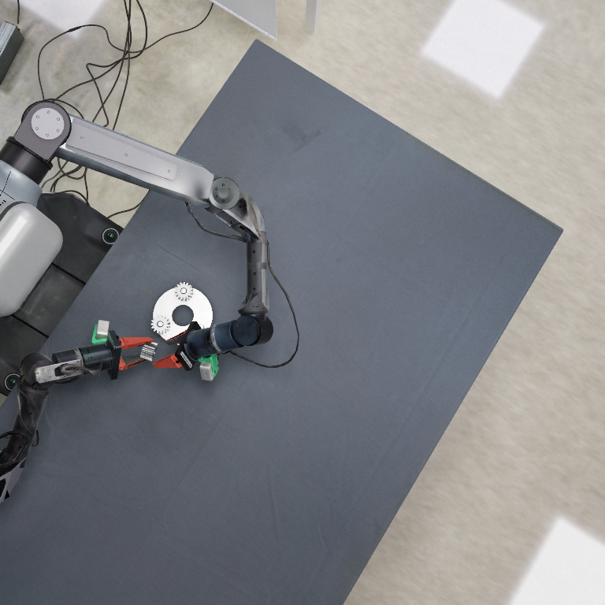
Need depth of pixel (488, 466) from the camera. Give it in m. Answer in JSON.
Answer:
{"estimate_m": 2.9}
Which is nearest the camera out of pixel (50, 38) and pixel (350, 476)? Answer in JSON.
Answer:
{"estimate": "pixel (350, 476)"}
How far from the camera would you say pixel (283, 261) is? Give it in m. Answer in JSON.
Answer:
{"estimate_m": 2.0}
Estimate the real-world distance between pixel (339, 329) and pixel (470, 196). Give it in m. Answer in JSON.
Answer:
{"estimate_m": 0.5}
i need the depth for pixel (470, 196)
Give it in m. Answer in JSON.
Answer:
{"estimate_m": 2.1}
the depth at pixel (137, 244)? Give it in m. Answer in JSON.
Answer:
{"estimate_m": 2.0}
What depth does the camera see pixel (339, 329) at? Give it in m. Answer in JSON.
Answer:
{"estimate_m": 2.0}
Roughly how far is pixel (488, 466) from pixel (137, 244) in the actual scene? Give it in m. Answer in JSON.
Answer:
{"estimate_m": 1.5}
